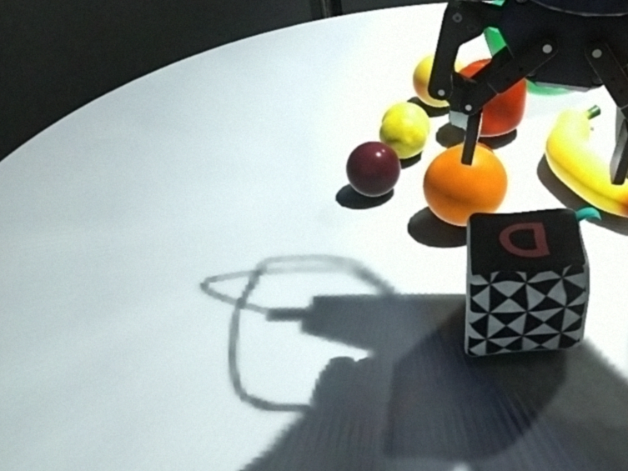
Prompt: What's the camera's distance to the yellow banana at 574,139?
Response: 681 millimeters

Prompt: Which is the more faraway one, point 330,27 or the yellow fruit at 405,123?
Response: point 330,27

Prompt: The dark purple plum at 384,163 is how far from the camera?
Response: 697 millimeters

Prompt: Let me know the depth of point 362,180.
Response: 703 millimeters

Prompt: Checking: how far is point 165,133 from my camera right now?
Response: 906 millimeters

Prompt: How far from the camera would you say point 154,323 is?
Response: 632 millimeters

